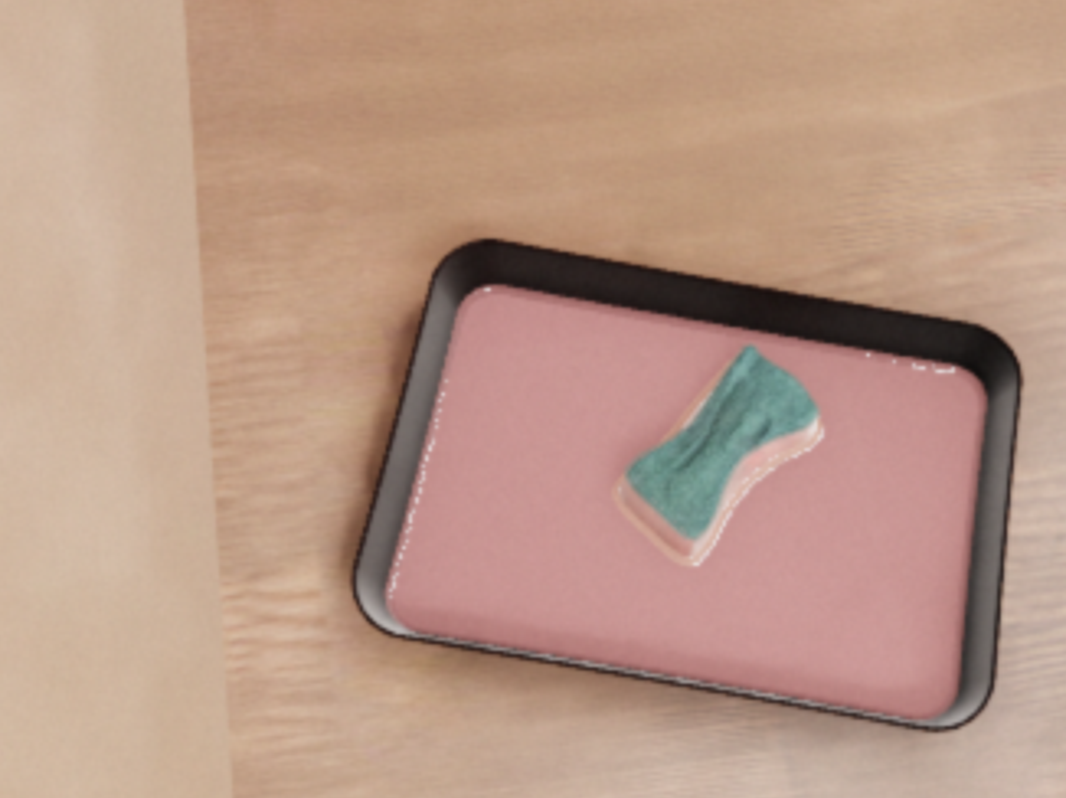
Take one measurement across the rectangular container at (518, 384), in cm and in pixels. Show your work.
True size ≈ 27.2 cm
Edge pixels: (392, 429), (1006, 536)
Size in the image = √((1006 − 392)² + (536 − 429)²) = 623 px
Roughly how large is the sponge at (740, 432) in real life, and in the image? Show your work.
True size ≈ 9.9 cm
Edge pixels: (641, 532), (797, 376)
Size in the image = √((797 − 641)² + (532 − 376)²) = 221 px
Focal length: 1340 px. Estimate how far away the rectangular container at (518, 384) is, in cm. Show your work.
Distance = focal length × true size / size in the image = 1340 × 27.2 / 623 = 58.5 cm
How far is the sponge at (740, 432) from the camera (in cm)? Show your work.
Distance = focal length × true size / size in the image = 1340 × 9.9 / 221 = 60.0 cm
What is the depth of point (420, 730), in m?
0.569
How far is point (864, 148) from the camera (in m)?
0.684
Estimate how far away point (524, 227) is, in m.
0.656
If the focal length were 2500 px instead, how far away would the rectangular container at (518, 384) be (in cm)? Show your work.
Distance = focal length × true size / size in the image = 2500 × 27.2 / 623 = 109.1 cm
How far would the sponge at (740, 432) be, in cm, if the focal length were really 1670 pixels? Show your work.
Distance = focal length × true size / size in the image = 1670 × 9.9 / 221 = 74.8 cm
